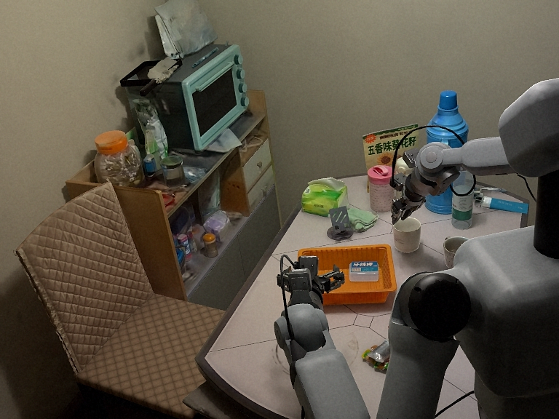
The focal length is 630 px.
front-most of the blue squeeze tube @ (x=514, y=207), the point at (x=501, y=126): point at (x=501, y=126)
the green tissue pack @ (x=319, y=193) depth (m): 2.0
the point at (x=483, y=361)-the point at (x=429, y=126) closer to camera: point at (x=483, y=361)
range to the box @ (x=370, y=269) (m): 1.7
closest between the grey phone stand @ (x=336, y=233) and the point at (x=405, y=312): point at (x=405, y=312)
